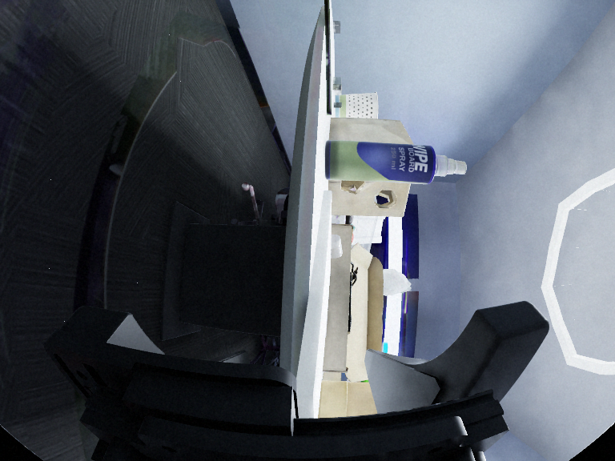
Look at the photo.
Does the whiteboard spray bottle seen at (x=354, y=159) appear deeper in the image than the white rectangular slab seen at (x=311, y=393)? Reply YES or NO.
YES
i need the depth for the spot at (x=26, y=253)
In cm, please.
~43.4 centimetres
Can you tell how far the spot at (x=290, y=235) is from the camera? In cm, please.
~21.0 centimetres
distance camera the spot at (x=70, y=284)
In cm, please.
~59.5 centimetres
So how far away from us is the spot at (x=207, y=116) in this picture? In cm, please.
~146.4 centimetres
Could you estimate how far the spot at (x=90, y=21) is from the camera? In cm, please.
~48.7 centimetres
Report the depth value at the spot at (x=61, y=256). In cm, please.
~56.5 centimetres
